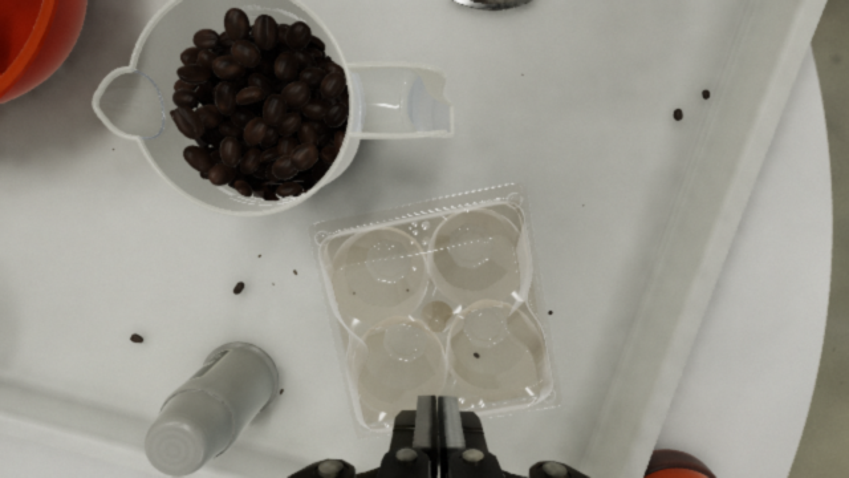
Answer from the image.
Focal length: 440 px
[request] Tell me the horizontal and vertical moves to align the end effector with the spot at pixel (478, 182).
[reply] 2.6 cm to the right; 9.1 cm up
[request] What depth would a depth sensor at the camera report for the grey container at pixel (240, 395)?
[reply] 22.3 cm
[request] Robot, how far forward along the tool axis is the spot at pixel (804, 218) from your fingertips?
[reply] 10.5 cm
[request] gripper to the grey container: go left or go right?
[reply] left
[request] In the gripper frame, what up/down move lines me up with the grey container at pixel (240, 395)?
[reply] 1.8 cm down
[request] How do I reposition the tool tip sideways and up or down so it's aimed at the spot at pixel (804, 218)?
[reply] 21.4 cm to the right; 7.1 cm up
